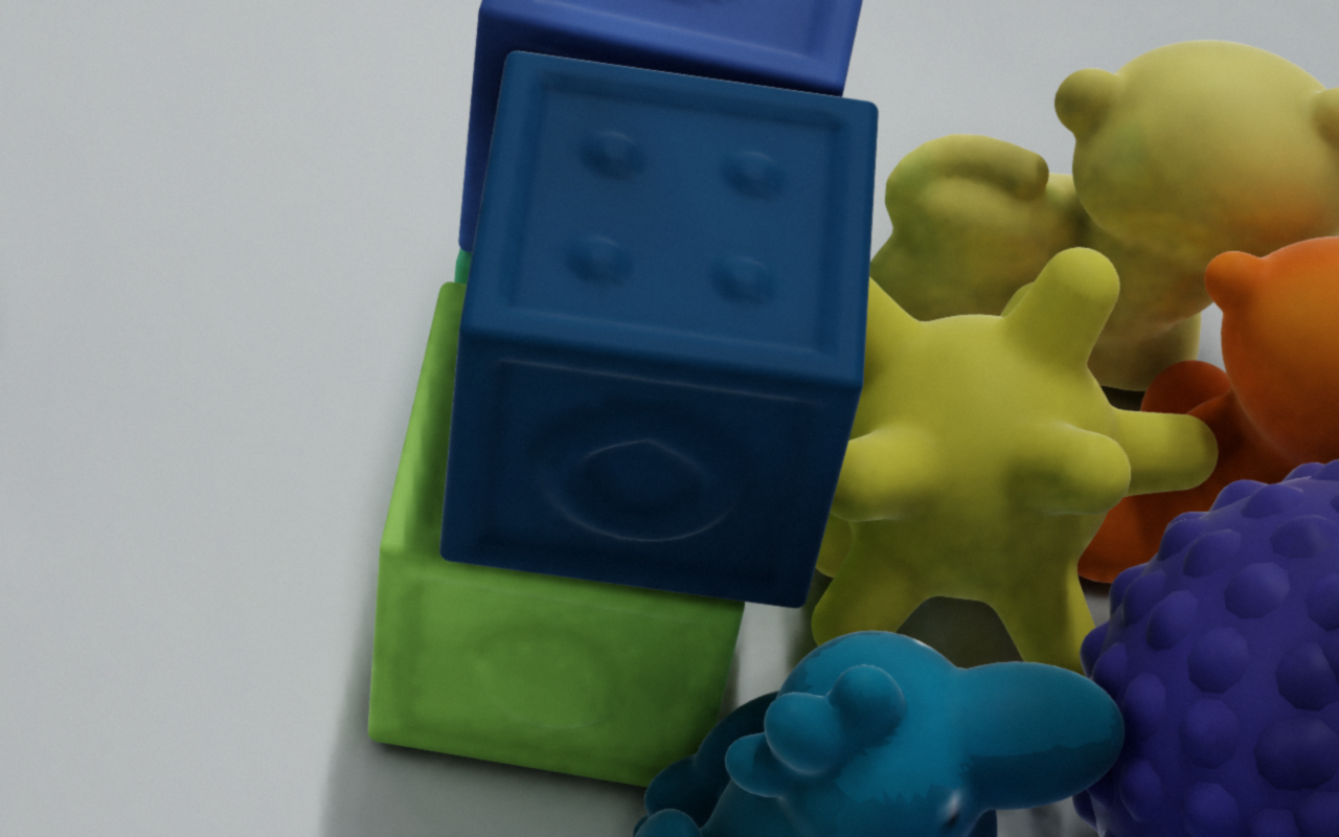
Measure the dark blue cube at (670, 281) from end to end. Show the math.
True size: about 7.4 cm
Endpoints: (628, 585), (700, 77)
Apparent size = sqrt((700 - 628)^2 + (585 - 77)^2) = 513 px
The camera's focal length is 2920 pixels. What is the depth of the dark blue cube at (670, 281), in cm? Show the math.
Depth = focal length * true size / apparent size = 2920 * 7.4 / 513 = 42.1 cm
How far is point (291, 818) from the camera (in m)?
0.461
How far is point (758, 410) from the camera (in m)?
0.397
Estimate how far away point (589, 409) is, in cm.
40.0
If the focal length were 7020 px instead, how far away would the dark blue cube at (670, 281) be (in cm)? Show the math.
Depth = focal length * true size / apparent size = 7020 * 7.4 / 513 = 101.3 cm
